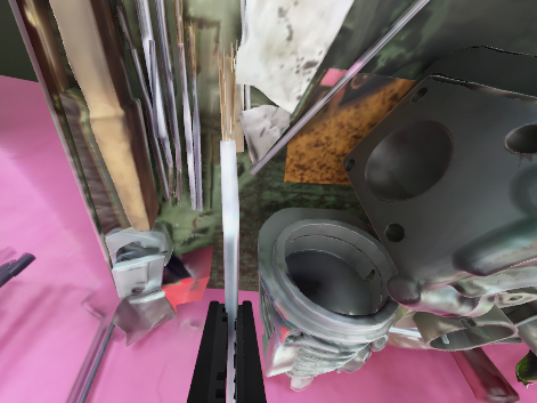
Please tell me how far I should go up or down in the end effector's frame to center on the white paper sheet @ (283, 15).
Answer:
up by 13.2 cm
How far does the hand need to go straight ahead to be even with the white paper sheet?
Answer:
7.0 cm
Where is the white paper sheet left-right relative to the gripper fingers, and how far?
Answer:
right by 2.8 cm
